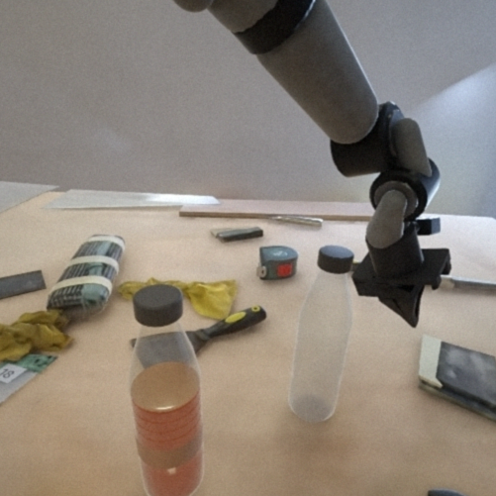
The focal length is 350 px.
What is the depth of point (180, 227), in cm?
92.8
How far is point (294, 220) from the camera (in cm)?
98.8
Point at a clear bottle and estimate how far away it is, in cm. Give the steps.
Location: (325, 360)
Opposite edges: (295, 342), (347, 350)
Size in the image = √((347 - 295)² + (350 - 342)²) = 53 px
Physical size ≈ 5.3 cm
Distance = focal length · physical size / size in the image = 350 · 5.3 / 53 = 35.0 cm
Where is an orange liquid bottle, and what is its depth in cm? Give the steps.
Location: (165, 478)
Opposite edges: (132, 417), (201, 408)
Size in the image = √((201 - 132)² + (417 - 408)²) = 70 px
Physical size ≈ 5.2 cm
Distance = focal length · physical size / size in the image = 350 · 5.2 / 70 = 26.0 cm
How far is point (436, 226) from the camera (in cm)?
46.0
